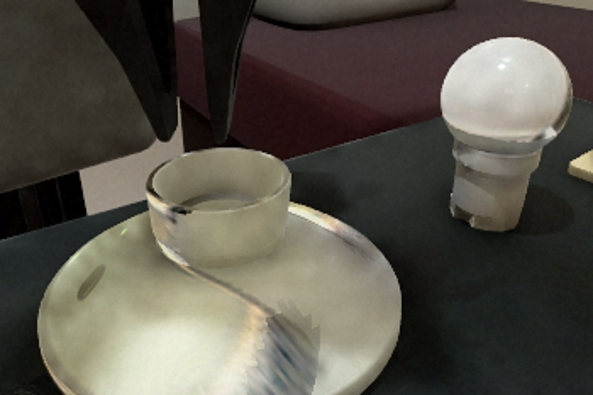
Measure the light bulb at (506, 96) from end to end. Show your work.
True size ≈ 5.3 cm
Edge pixels: (506, 37), (506, 152)
Size in the image = 152 − 37 = 115 px
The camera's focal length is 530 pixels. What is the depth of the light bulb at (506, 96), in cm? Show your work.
Depth = focal length × true size / size in the image = 530 × 5.3 / 115 = 24.4 cm
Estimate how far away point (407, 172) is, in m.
0.332
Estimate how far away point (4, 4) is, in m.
0.302
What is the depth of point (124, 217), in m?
0.290
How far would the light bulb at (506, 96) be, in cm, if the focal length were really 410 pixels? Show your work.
Depth = focal length × true size / size in the image = 410 × 5.3 / 115 = 18.9 cm
